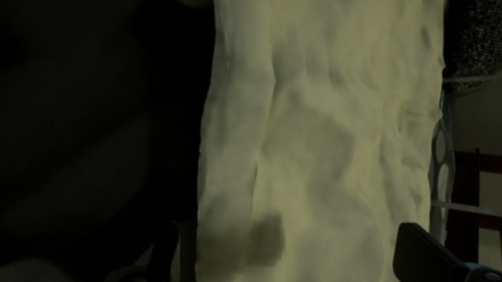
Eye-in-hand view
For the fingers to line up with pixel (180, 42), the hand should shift 0.040 meters left.
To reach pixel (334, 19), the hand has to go right.
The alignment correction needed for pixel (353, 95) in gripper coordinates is 0.033 meters right and 0.052 meters up.
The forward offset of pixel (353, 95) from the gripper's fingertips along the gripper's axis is 0.026 meters.
